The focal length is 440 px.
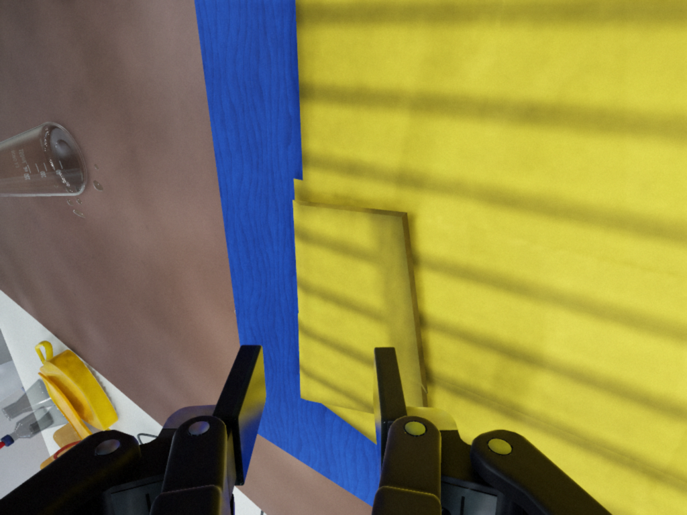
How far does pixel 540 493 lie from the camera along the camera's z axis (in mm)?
84

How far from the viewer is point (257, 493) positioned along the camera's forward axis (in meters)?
0.568

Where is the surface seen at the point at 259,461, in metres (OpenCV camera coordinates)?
(-0.102, 0.246, 0.532)

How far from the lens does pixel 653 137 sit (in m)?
0.112

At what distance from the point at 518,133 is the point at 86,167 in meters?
0.512

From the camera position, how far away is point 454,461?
0.100 meters

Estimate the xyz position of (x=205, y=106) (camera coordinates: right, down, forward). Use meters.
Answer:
(-0.110, -0.120, 0.351)

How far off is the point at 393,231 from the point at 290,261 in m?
0.070

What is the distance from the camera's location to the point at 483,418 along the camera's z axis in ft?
0.582

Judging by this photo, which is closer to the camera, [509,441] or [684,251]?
[509,441]

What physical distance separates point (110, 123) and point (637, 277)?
466 millimetres

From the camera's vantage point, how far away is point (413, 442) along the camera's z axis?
3.82 inches

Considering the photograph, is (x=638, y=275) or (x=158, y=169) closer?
(x=638, y=275)

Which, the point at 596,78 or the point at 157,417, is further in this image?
the point at 157,417

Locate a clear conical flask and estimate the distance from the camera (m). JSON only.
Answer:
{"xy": [41, 162], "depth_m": 0.465}

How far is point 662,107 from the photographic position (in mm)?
108

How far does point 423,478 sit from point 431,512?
0.039 feet

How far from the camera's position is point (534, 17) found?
116mm
